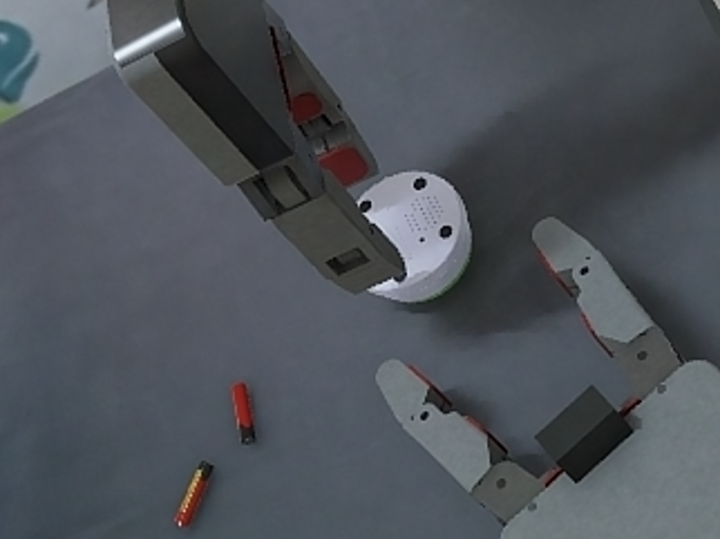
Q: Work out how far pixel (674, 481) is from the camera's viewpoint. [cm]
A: 66.9
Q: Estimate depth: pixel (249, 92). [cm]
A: 66.5
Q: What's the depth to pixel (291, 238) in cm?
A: 75.9
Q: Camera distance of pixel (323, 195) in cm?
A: 73.4
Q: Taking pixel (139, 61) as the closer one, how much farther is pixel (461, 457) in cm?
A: 13.3
